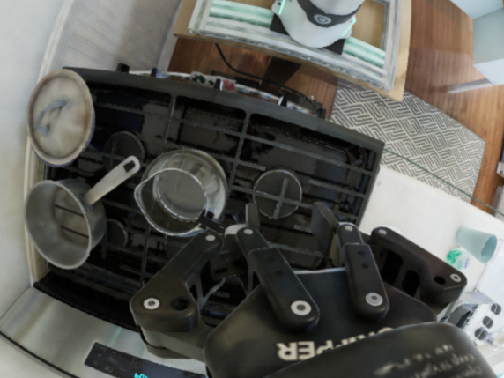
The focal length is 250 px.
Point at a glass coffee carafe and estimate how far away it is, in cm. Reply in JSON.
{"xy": [179, 179], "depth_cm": 48.3}
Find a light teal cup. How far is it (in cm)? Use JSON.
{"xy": [480, 243], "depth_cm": 44.5}
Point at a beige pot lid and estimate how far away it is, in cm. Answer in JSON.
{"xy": [65, 108], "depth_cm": 38.4}
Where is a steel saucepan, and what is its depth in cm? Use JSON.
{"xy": [42, 213], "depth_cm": 46.4}
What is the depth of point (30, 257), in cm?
54.9
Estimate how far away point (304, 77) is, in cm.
132.0
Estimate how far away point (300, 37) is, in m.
0.455
